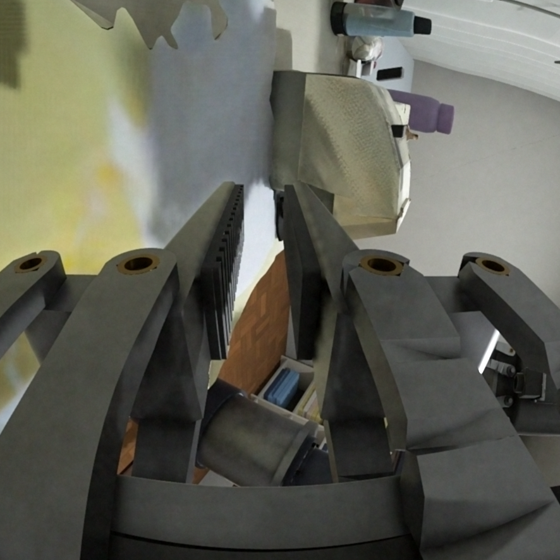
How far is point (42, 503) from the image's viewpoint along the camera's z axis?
0.042ft

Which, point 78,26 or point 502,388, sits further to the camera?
point 502,388

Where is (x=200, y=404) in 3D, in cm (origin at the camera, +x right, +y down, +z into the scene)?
(-1.3, 2.0, 4.9)

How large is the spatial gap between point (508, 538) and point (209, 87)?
20.4 centimetres

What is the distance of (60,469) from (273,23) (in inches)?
10.29

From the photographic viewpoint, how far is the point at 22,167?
4.18 inches

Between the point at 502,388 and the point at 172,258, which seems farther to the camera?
the point at 502,388

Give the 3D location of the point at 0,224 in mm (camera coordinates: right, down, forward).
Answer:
(-125, -23, 107)

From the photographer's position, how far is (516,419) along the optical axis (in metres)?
0.220

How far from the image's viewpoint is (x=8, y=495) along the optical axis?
1.2cm

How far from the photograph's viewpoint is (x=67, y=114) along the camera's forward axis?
0.367ft

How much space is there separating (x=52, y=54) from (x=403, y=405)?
0.173 m

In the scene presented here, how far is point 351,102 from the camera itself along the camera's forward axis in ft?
0.646

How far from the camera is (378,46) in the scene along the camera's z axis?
1.861 feet

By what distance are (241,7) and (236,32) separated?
19 mm

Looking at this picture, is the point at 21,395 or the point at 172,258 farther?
the point at 21,395

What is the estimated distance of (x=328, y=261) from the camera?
5.3cm
